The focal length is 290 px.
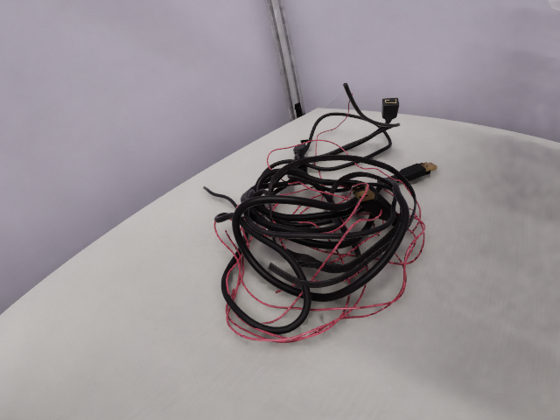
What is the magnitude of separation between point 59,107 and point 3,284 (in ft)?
0.868

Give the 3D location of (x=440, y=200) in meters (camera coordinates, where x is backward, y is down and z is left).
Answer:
(-0.250, -0.009, -0.157)

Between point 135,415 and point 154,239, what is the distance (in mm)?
193

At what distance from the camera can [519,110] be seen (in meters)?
0.329

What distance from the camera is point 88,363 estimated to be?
16.5 cm

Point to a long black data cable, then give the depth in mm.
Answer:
(303, 316), 171 mm

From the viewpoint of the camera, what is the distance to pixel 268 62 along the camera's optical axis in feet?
1.790

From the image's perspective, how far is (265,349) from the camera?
0.164m

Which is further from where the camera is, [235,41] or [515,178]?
[235,41]

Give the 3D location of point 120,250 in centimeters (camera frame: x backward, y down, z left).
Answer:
(-28.5, 4.6, 17.9)

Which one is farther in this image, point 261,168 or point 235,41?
point 235,41

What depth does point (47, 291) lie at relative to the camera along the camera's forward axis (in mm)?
243

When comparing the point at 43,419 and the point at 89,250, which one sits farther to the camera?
the point at 89,250

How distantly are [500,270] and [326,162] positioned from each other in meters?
0.247

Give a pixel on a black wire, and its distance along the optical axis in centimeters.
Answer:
[297, 234], 17.7 centimeters

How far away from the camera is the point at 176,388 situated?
0.482 ft

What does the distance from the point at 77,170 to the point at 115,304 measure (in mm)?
228

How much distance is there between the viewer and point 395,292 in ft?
0.587

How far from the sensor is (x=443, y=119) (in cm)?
43.1
